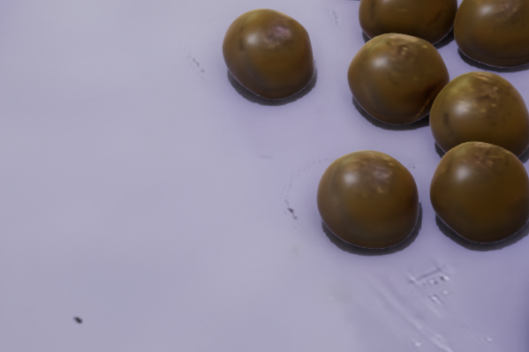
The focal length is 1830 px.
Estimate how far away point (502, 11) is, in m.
1.19
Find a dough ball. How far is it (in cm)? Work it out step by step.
Location: (404, 95)
Endpoints: (371, 116), (421, 38)
Apparent span = √((421 − 371)² + (116 − 38)²) = 93 px
Physical span ≈ 6.1 cm
Depth = focal length × physical span / apparent span = 1830 × 6.1 / 93 = 120.0 cm
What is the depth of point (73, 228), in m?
1.11
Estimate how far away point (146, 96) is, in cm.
119.3
